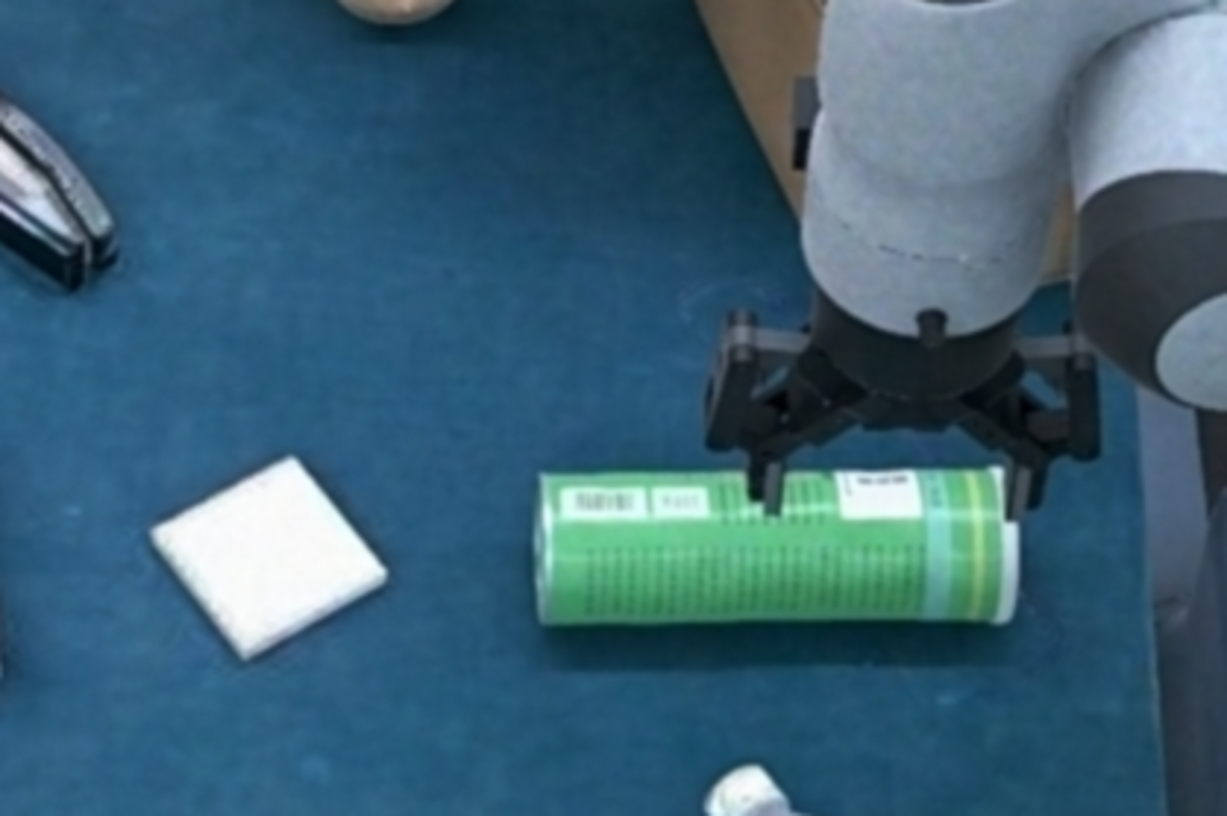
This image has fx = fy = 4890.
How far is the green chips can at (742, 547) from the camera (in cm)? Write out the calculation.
Real size ~ 20.6 cm
Edge pixels: (534, 549), (1000, 545)
Size in the image = sqrt((1000 - 534)**2 + (549 - 545)**2) = 466 px
Depth = focal length * real size / size in the image = 4890 * 20.6 / 466 = 216.2 cm
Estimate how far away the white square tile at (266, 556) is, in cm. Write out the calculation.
Real size ~ 7.9 cm
Edge pixels: (197, 595), (340, 516)
Size in the image = sqrt((340 - 197)**2 + (595 - 516)**2) = 163 px
Depth = focal length * real size / size in the image = 4890 * 7.9 / 163 = 237.0 cm
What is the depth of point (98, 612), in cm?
222.9
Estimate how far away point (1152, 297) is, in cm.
159.5
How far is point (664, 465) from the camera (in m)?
2.275
